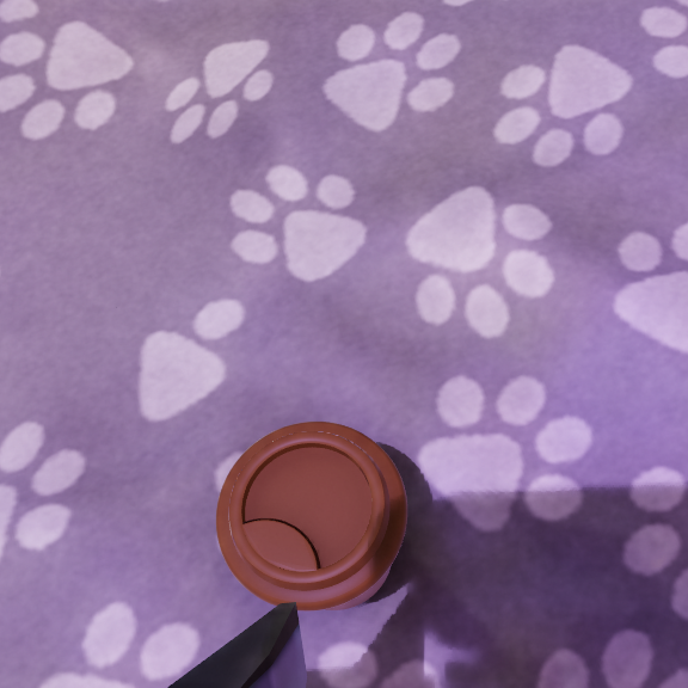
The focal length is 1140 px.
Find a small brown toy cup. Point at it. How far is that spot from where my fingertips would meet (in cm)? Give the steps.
Where the fingertips would meet: at (531, 627), depth ~ 13.7 cm
Small brown toy cup: at (323, 515), depth ~ 19.5 cm
Forward = object depth - fingertip depth = 19.5 - 13.7 = 5.8 cm
Right of the fingertips ~ -3.2 cm
Down from the fingertips ~ -0.5 cm
Straight-line distance = sqrt(forward**2 + right**2 + down**2) = sqrt(5.8**2 + (-3.2)**2 + (-0.5)**2) = 6.6 cm
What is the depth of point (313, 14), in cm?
29.8
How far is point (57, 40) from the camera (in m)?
0.294
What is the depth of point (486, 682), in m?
0.216
